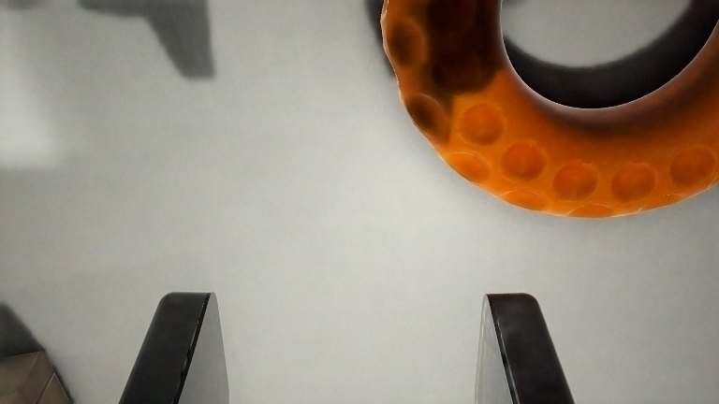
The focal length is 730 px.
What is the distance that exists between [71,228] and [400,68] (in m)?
0.088

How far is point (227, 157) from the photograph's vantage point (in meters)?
0.162

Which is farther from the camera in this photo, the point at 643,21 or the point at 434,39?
the point at 643,21

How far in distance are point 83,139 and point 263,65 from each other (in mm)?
44

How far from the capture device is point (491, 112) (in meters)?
0.135

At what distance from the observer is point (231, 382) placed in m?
0.192

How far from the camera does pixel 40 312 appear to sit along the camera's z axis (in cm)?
18.1

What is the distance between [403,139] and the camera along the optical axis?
16.1 cm

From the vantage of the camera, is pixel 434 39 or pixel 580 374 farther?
pixel 580 374

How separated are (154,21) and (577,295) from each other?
11.8 cm

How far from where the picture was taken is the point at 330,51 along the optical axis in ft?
0.498

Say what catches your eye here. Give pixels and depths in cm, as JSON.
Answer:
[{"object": "orange donut toy", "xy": [674, 137], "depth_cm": 13.8}]

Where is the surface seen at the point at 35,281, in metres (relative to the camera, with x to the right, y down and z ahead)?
(-0.079, 0.019, 0.176)

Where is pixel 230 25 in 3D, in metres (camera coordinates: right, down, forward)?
(-0.026, -0.036, 0.149)

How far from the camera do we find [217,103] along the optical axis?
0.156 metres

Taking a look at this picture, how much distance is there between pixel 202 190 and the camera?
0.544ft

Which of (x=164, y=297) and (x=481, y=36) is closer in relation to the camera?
(x=164, y=297)

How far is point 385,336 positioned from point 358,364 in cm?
1.1
